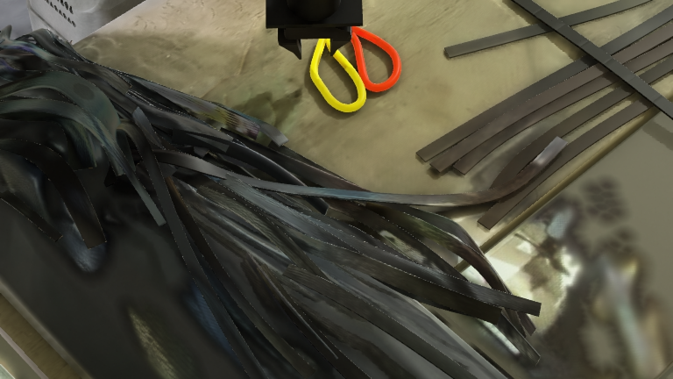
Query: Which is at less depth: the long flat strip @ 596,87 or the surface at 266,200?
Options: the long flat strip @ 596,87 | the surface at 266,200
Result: the surface at 266,200
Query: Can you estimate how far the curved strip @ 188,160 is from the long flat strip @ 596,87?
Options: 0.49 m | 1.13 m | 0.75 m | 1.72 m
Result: 0.49 m
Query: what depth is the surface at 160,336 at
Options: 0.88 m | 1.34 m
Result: 1.34 m
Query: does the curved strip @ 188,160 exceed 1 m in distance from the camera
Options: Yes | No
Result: Yes
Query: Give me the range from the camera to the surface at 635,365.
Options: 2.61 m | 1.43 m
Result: 1.43 m
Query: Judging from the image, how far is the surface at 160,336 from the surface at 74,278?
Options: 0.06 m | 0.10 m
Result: 0.10 m
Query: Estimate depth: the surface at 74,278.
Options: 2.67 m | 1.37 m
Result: 1.37 m
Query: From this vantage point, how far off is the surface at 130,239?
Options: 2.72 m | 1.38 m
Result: 1.38 m
